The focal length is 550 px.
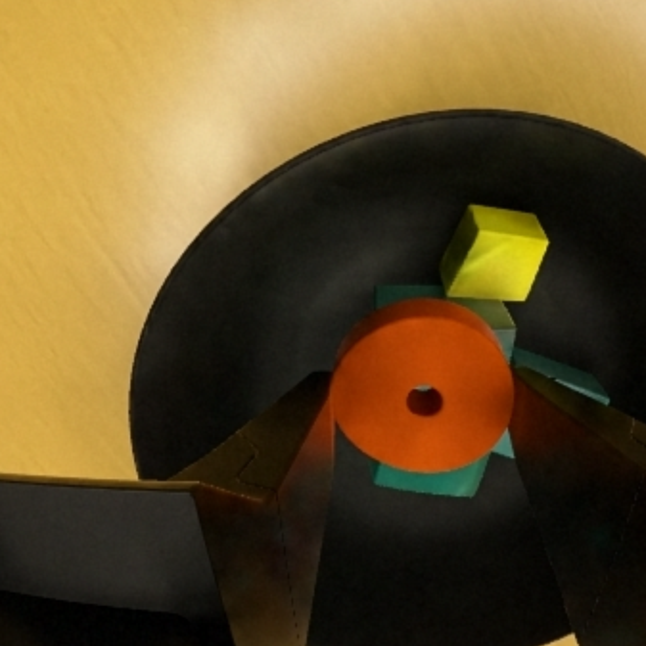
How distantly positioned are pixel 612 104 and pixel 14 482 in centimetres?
18.8

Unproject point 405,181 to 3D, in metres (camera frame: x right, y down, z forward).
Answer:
(0.023, -0.040, 0.149)

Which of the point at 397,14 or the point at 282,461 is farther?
the point at 397,14

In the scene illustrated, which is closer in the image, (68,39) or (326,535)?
(68,39)

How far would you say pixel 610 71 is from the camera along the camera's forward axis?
0.15 metres

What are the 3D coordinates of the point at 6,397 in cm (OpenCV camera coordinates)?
(-13.4, 2.9, 20.4)

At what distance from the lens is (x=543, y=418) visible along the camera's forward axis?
3.48 inches

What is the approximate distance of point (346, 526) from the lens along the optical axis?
0.626 ft

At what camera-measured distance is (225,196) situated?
17.3cm

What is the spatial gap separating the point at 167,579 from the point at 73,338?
0.17 meters

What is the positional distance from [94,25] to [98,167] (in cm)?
4.9

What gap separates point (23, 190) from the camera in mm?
173

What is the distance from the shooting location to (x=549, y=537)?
3.38 inches

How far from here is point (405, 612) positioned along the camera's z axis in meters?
0.17

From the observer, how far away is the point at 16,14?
15.0 cm

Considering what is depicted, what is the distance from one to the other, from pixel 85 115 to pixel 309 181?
90 mm

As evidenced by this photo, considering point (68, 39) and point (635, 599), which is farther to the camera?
point (68, 39)

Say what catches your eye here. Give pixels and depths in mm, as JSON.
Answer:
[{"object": "yellow block", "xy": [501, 253], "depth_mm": 149}, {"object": "orange disc", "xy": [451, 344], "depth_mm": 101}]
